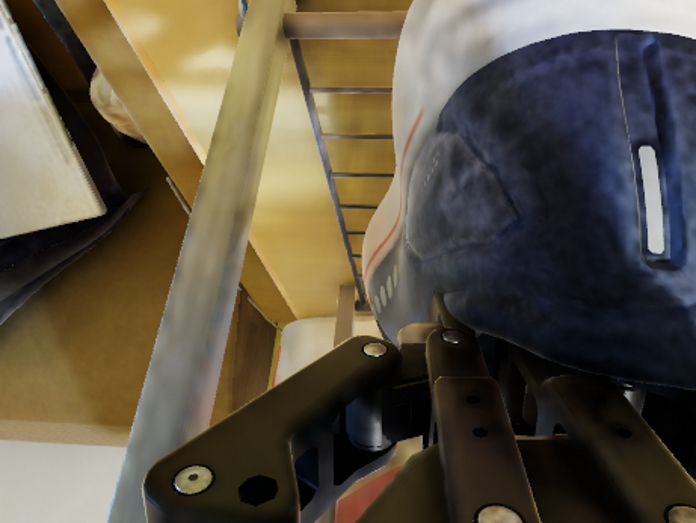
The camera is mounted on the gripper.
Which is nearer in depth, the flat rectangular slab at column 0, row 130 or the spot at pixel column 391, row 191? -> spot at pixel column 391, row 191
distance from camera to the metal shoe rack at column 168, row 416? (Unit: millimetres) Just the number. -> 138
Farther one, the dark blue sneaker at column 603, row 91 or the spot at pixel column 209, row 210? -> spot at pixel column 209, row 210
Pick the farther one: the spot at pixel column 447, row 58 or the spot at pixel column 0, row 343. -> spot at pixel column 0, row 343
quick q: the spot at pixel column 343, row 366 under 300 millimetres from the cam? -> Yes
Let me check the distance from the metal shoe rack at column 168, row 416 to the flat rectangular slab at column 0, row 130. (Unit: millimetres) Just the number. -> 577
